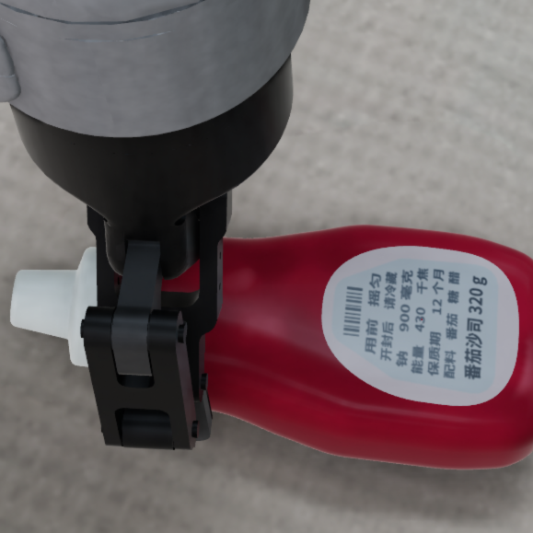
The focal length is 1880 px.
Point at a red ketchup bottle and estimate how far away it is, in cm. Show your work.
Pixel: (469, 307)
Endpoints: (369, 460), (395, 226)
Size in pixels = sqrt((395 - 369)^2 + (460 - 226)^2) = 235 px
True size: about 7.8 cm
Depth = focal length * true size / size in pixels = 1880 * 7.8 / 235 = 62.4 cm
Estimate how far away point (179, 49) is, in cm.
41.9
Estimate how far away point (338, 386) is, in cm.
59.3
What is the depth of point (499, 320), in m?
0.61
